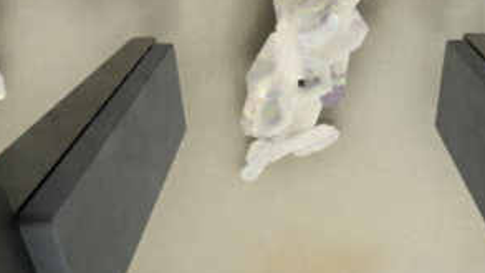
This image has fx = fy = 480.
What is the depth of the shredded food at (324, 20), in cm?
9.4
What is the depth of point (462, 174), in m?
0.077
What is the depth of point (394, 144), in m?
0.115
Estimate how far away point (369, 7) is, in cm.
9.9
